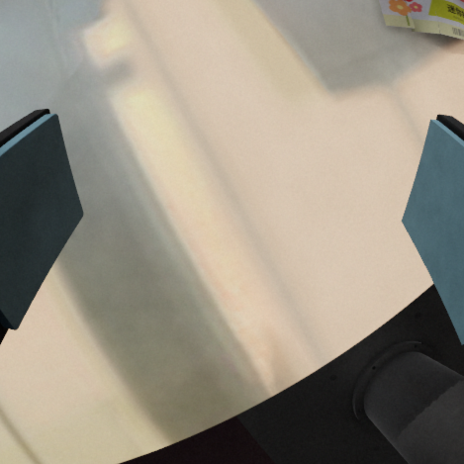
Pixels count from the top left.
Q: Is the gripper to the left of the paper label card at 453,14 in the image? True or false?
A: true
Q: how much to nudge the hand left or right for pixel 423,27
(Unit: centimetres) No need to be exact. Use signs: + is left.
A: -13
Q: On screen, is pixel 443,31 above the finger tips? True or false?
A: true
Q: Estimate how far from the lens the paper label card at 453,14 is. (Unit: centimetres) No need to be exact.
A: 19
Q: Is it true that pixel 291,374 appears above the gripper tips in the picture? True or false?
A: false
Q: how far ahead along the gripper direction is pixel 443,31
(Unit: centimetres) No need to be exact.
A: 17
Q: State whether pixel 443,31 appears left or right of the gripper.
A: right
